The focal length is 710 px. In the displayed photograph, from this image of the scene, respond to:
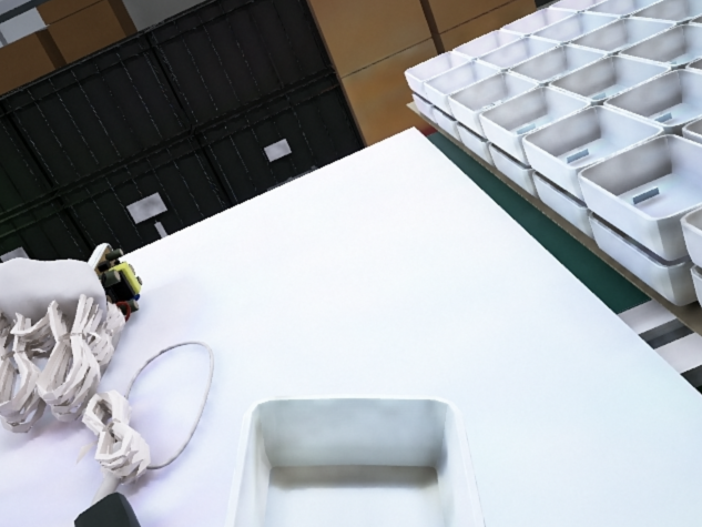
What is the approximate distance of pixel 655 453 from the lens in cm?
18.7

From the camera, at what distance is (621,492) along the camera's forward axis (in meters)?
0.181

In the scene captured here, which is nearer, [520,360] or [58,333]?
[520,360]

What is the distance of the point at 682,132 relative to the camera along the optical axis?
0.271 meters

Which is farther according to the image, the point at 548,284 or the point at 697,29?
the point at 697,29

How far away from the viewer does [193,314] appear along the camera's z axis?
38.6 cm

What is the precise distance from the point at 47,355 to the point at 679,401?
1.009 feet

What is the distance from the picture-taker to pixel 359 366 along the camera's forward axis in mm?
277

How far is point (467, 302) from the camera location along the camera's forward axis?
11.34 inches

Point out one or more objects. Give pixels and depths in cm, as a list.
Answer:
- open rectangular container (446,63): 54.8 cm

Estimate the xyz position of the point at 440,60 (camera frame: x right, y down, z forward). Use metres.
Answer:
(0.068, -0.155, 0.547)

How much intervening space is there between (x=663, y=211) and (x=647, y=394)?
0.258 feet

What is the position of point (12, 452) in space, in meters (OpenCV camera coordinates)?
(-0.159, 0.088, 0.326)

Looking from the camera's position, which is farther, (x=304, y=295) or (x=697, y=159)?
(x=304, y=295)

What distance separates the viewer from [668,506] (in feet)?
0.565

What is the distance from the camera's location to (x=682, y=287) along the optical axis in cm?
23.0

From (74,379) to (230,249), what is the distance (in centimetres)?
15.9

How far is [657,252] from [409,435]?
134mm
